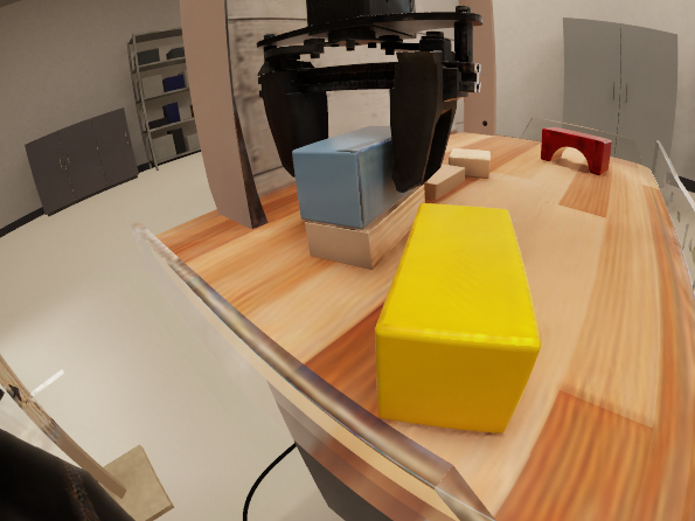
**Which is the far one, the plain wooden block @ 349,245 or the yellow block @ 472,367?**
That's the plain wooden block.

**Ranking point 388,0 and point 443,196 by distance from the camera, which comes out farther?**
Point 443,196, I'd say.

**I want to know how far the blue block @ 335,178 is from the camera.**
Estimated at 112 mm.

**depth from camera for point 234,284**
Depth: 124 mm.

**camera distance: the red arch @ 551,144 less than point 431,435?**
No

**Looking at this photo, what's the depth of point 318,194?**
Looks like 120 mm.

